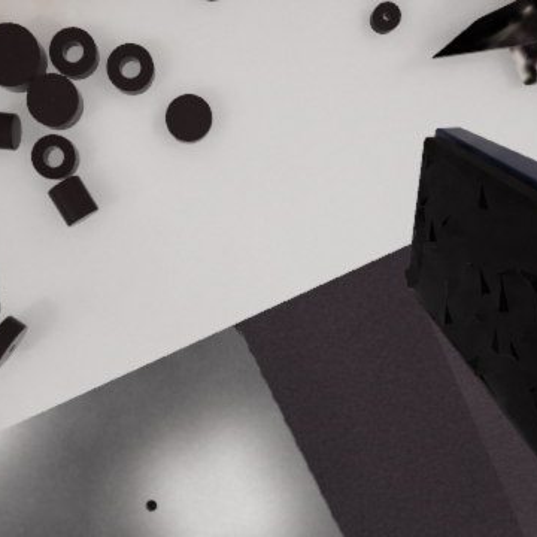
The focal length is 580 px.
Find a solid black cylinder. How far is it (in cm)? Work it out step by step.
Location: (61, 97)
Endpoints: (27, 101), (83, 101)
Span in pixels = 83 - 27 = 56 px
True span ~ 2.3 cm
Depth = focal length * true span / span in pixels = 580 * 2.3 / 56 = 23.8 cm
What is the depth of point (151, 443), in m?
0.627
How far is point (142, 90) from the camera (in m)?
0.248
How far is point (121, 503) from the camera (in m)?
0.633
